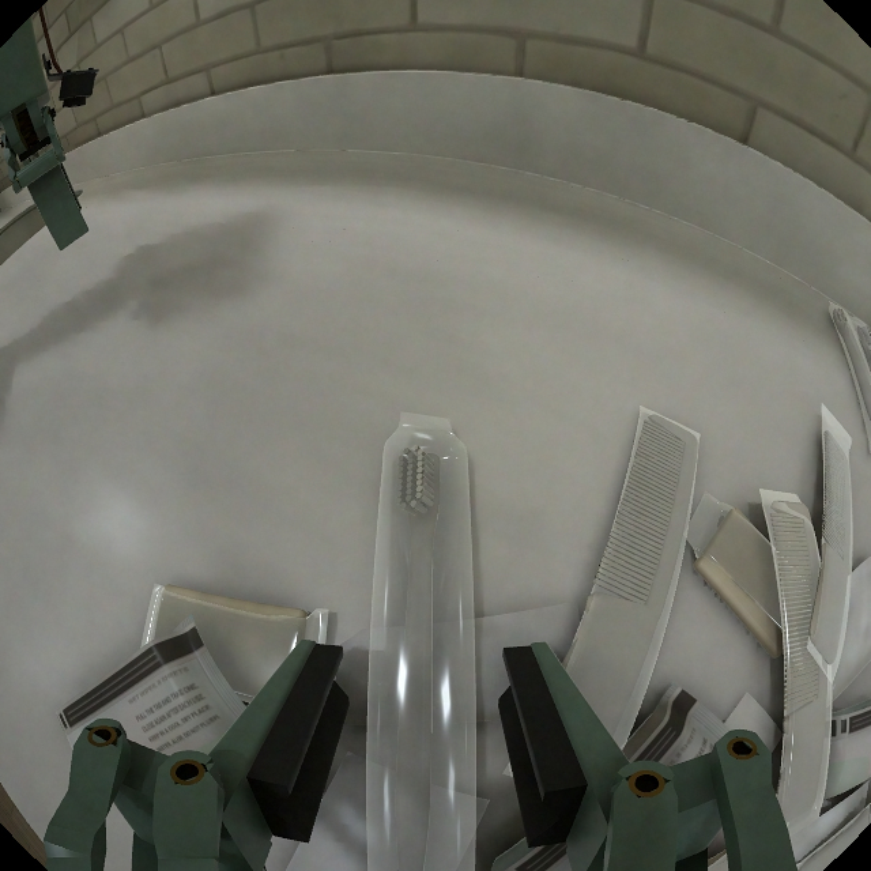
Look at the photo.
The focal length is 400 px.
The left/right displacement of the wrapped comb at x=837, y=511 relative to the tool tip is 19.7 centimetres right.
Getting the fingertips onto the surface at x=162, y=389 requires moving 14.3 centimetres left, 8.7 centimetres up and 8.8 centimetres forward.
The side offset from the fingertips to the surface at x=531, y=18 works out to 8.6 centimetres right.
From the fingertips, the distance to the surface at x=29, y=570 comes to 20.4 centimetres.
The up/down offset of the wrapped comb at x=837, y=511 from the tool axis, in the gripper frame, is 2.9 centimetres up.
